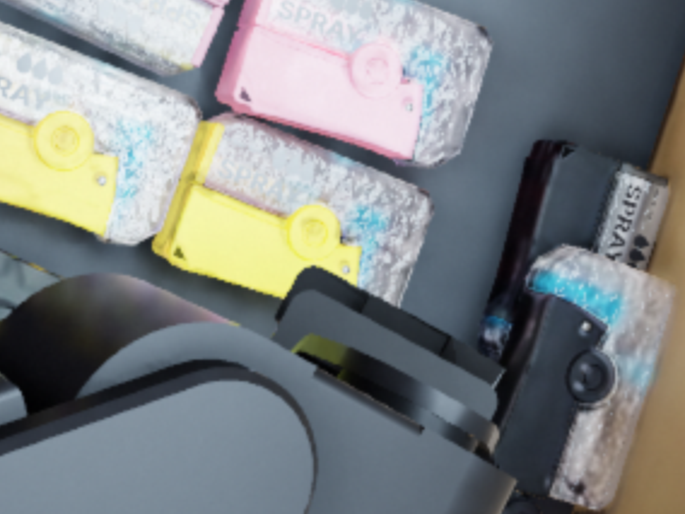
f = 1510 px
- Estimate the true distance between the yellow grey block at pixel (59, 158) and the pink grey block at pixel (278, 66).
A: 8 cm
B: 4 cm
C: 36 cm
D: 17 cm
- A: 8 cm
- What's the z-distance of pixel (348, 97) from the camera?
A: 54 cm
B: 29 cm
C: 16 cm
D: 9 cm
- A: 54 cm
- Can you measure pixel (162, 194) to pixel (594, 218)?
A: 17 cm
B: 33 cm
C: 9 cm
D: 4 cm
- A: 17 cm
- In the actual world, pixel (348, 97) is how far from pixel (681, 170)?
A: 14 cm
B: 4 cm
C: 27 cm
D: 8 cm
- A: 14 cm
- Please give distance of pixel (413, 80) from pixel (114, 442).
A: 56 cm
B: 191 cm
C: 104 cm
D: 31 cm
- D: 31 cm
